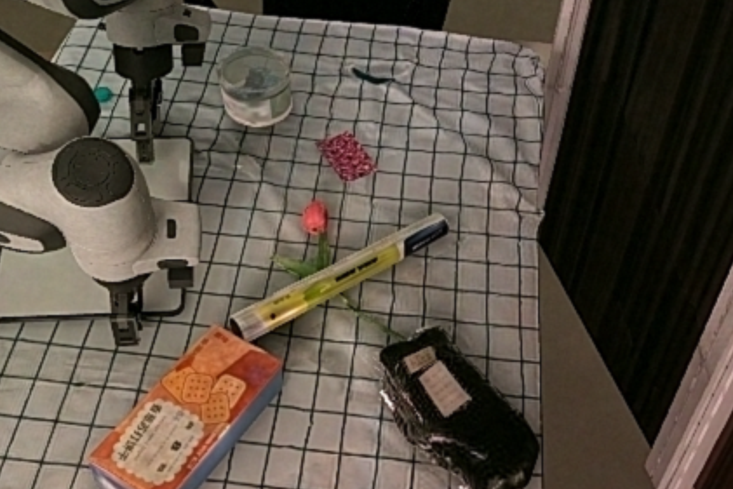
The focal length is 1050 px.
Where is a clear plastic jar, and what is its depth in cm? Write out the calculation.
Position in the image: (270, 110)
Opposite edges: (224, 108), (292, 101)
Apparent size = sqrt((292 - 224)^2 + (108 - 101)^2) = 68 px
Actual size: about 9.5 cm
Distance = focal length * actual size / apparent size = 1050 * 9.5 / 68 = 146.7 cm
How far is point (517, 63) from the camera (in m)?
1.63
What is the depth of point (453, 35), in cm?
167.0
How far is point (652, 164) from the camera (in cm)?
176.0
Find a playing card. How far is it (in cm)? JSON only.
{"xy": [359, 162], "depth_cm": 144.2}
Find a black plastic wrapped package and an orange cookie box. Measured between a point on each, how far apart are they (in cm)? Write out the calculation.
Black plastic wrapped package: at (439, 427), depth: about 112.3 cm
Orange cookie box: at (162, 462), depth: about 104.1 cm
Gap in the image plane: about 27.7 cm
Depth gap = 112.3 - 104.1 = 8.2 cm
Straight-line distance = sqrt(gap in the image plane^2 + depth gap^2) = sqrt(27.7^2 + 8.2^2) = 28.9 cm
